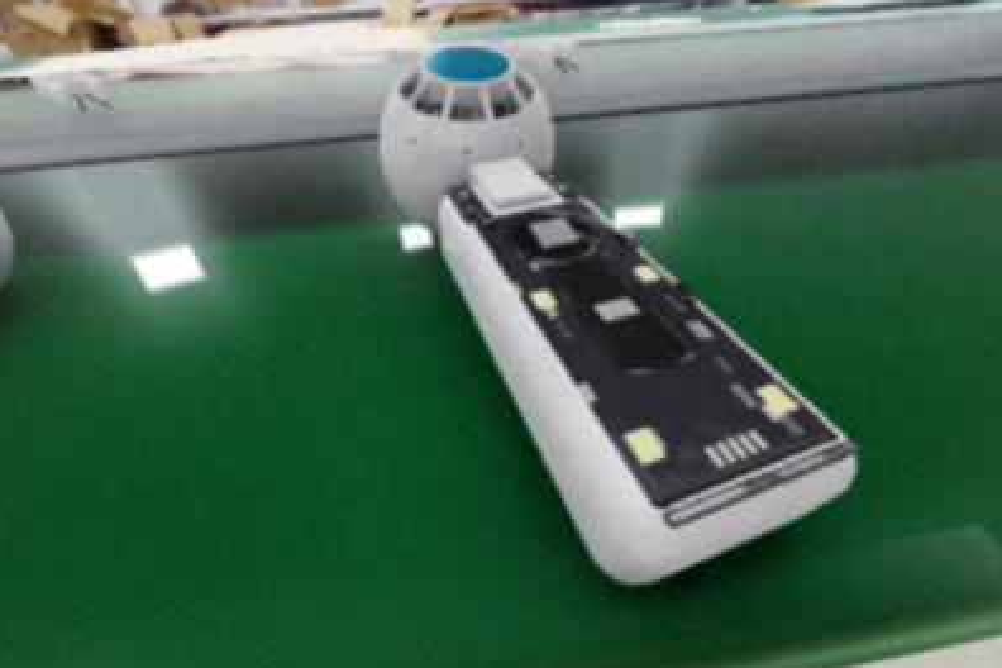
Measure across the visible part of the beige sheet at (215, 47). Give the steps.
Actual size ≈ 62.1 cm
Opposite edges: (33, 61), (439, 32)
Apparent size = √((439 − 33)² + (61 − 32)²) = 407 px
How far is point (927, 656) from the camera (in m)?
0.053
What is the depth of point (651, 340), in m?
0.074
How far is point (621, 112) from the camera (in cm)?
28.9
